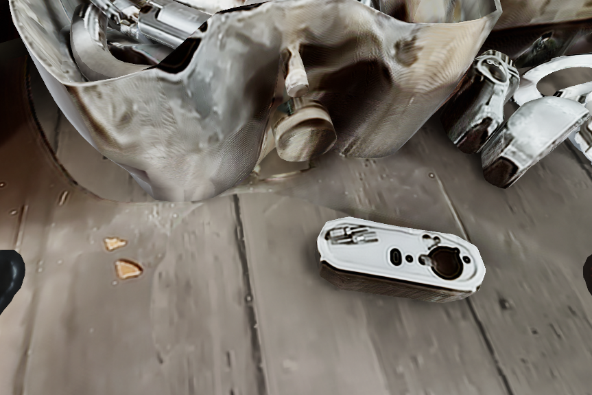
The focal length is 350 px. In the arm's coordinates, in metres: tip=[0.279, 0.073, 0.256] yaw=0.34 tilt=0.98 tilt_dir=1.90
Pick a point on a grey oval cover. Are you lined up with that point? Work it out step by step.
Grey oval cover: pixel (409, 251)
Spot straight below the gripper: (286, 347)
Error right in the picture ~ 0.097 m
Error up in the picture ~ 0.067 m
Picture right, in the arm's axes = (cos(yaw), sin(yaw)) = (cos(0.34), sin(0.34)) = (0.943, 0.333)
Picture up, in the arm's axes = (-sin(yaw), cos(yaw)) = (-0.333, 0.943)
Move = error right * picture right + error up * picture up = 0.097 * (0.943, 0.333) + 0.067 * (-0.333, 0.943) = (0.069, 0.095) m
Goal = tip + move = (0.279, 0.073) + (0.069, 0.095) = (0.348, 0.168) m
Length of the move = sqrt(0.069**2 + 0.095**2) = 0.117 m
Lined up (within 0.02 m)? 0.117 >= 0.02, so no
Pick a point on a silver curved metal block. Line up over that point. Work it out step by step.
Silver curved metal block: pixel (505, 157)
Spot straight below the gripper: (286, 347)
Error right in the picture ~ 0.199 m
Error up in the picture ~ 0.155 m
Picture right, in the arm's axes = (cos(yaw), sin(yaw)) = (cos(0.34), sin(0.34)) = (0.943, 0.333)
Picture up, in the arm's axes = (-sin(yaw), cos(yaw)) = (-0.333, 0.943)
Move = error right * picture right + error up * picture up = 0.199 * (0.943, 0.333) + 0.155 * (-0.333, 0.943) = (0.136, 0.212) m
Goal = tip + move = (0.279, 0.073) + (0.136, 0.212) = (0.415, 0.285) m
Length of the move = sqrt(0.136**2 + 0.212**2) = 0.252 m
Already lined up (within 0.02 m)? 0.252 >= 0.02, so no
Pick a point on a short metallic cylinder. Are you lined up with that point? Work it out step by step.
Short metallic cylinder: pixel (164, 17)
Spot straight below the gripper: (286, 347)
Error right in the picture ~ -0.102 m
Error up in the picture ~ 0.243 m
Picture right, in the arm's axes = (cos(yaw), sin(yaw)) = (cos(0.34), sin(0.34)) = (0.943, 0.333)
Picture up, in the arm's axes = (-sin(yaw), cos(yaw)) = (-0.333, 0.943)
Move = error right * picture right + error up * picture up = -0.102 * (0.943, 0.333) + 0.243 * (-0.333, 0.943) = (-0.177, 0.195) m
Goal = tip + move = (0.279, 0.073) + (-0.177, 0.195) = (0.102, 0.268) m
Length of the move = sqrt((-0.177)**2 + 0.195**2) = 0.263 m
Lined up (within 0.02 m)? 0.263 >= 0.02, so no
